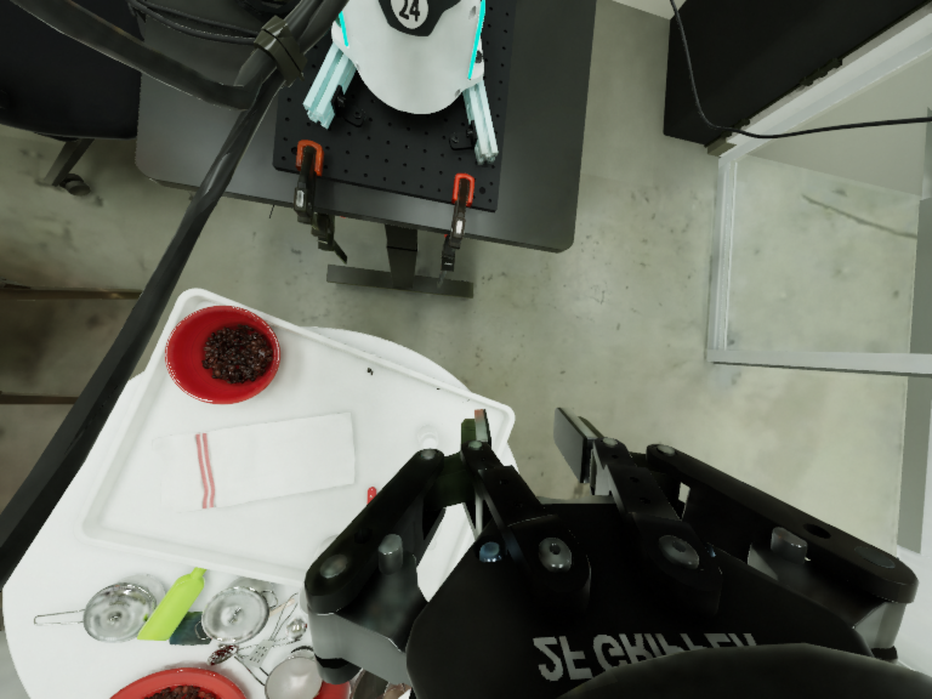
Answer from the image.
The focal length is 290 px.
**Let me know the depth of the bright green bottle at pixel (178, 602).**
Around 48.8 cm

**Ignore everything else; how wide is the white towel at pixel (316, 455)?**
Around 14.1 cm

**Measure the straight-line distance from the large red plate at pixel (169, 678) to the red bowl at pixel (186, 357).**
Around 56.0 cm

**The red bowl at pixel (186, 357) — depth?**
Around 47.5 cm

